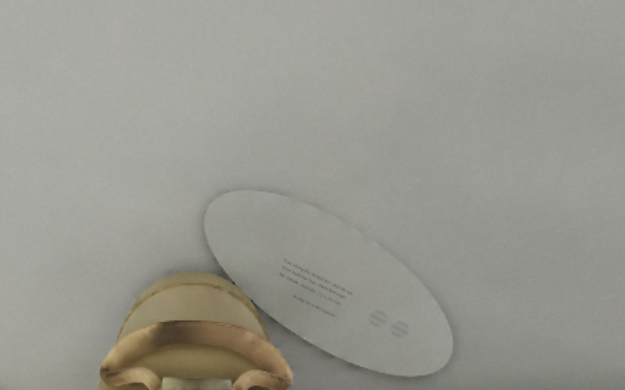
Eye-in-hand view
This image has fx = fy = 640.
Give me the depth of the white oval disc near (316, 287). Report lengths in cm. 43.4 cm.
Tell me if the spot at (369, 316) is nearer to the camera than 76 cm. Yep.
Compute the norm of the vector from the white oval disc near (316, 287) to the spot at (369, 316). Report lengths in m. 0.041 m.
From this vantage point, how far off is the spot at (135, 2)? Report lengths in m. 0.409 m.
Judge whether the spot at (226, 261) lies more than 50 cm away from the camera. Nope.
